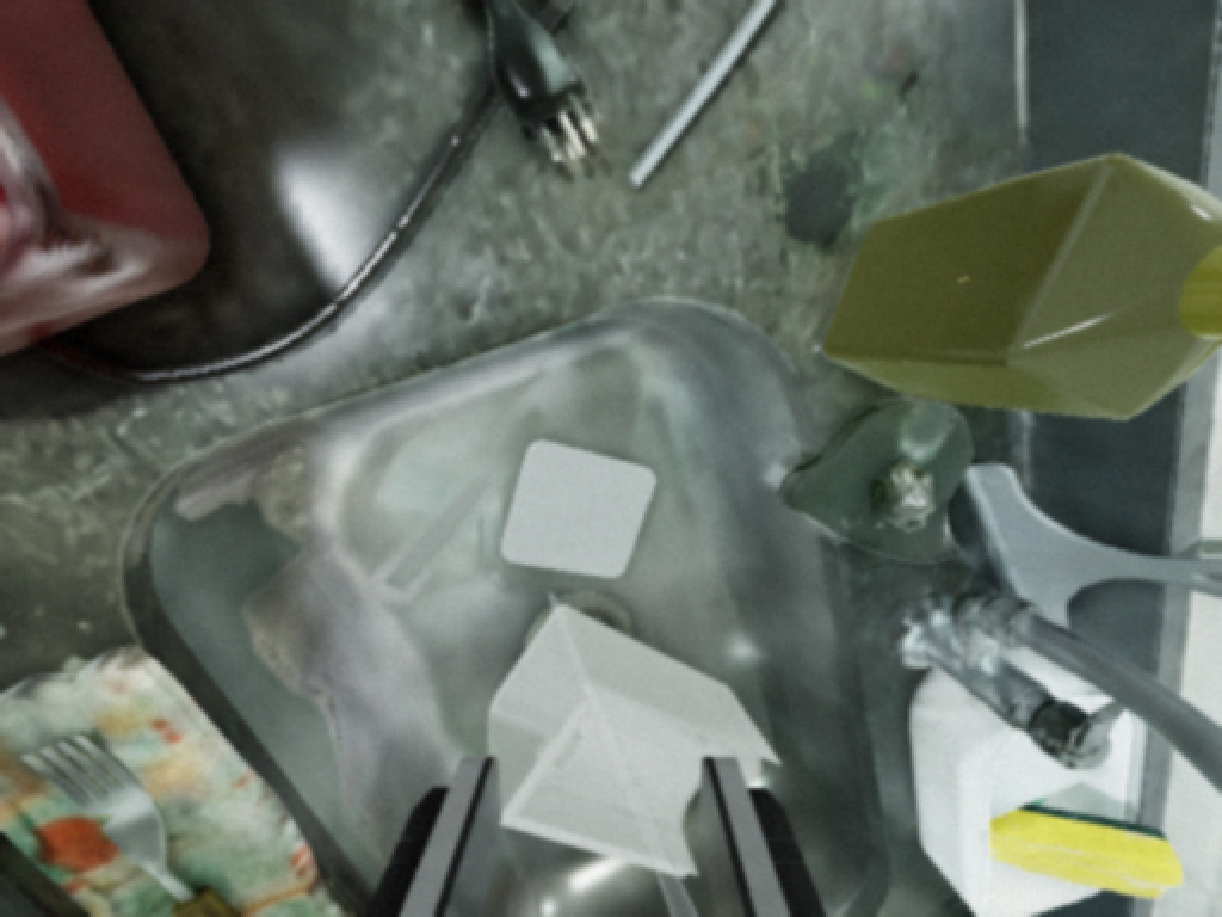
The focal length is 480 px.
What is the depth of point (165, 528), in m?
0.215
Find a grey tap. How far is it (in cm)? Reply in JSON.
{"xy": [970, 660], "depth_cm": 26.9}
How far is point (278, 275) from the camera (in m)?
0.177
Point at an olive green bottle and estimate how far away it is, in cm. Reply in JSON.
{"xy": [1022, 287], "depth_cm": 15.7}
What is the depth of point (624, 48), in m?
0.187
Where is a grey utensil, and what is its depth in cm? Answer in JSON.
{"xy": [1025, 538], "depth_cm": 28.4}
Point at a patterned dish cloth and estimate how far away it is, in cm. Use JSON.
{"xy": [213, 810], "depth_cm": 21.5}
